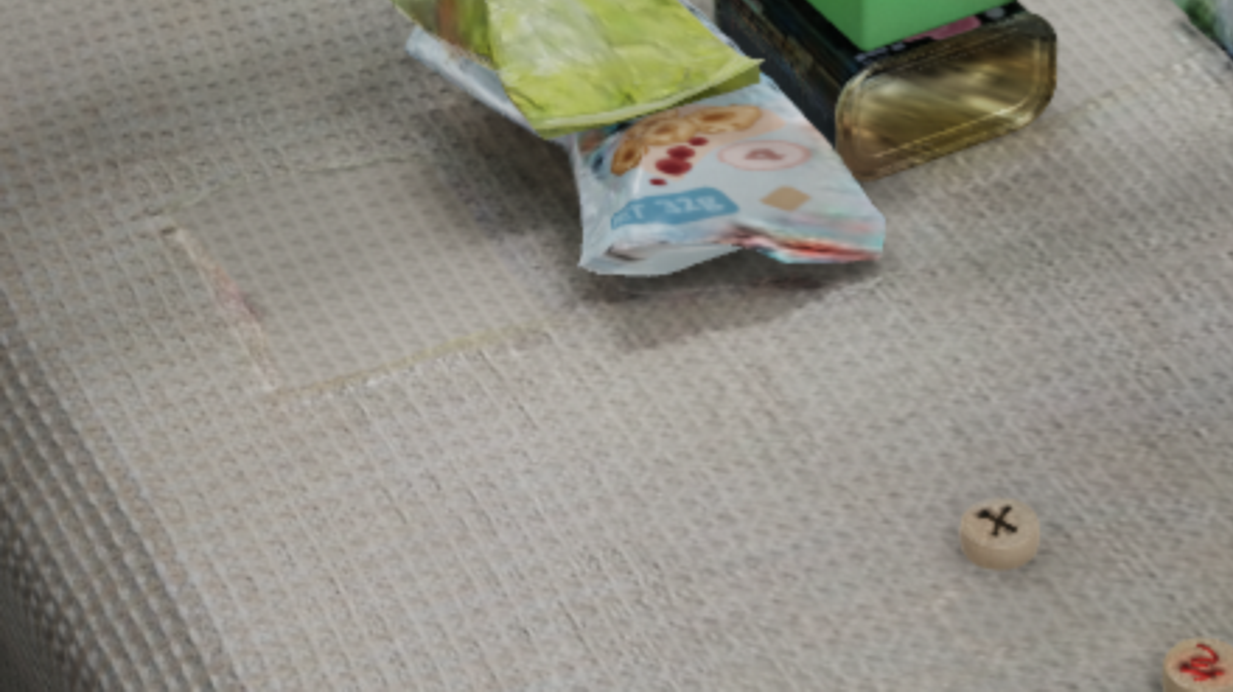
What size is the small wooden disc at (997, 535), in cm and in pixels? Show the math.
Physical span: about 2.6 cm
Edge pixels: (958, 535), (1039, 535)
Span in pixels = 1039 - 958 = 81 px
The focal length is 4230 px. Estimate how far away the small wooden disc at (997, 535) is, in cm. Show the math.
Depth = focal length * physical span / span in pixels = 4230 * 2.6 / 81 = 135.8 cm
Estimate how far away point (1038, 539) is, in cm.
133.2
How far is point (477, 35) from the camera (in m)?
1.441
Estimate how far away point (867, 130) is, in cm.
148.9
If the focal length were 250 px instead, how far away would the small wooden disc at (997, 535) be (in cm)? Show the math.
Depth = focal length * physical span / span in pixels = 250 * 2.6 / 81 = 8.0 cm
